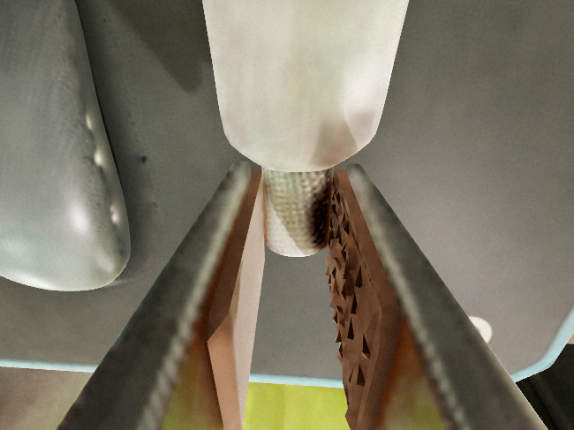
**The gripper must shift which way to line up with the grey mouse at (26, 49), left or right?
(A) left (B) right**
(A) left

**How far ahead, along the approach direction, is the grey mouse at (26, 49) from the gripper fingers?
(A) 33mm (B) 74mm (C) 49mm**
(A) 33mm

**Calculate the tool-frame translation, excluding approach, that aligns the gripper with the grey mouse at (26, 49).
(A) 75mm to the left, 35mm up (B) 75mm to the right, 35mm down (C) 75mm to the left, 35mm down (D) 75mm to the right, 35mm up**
(A) 75mm to the left, 35mm up

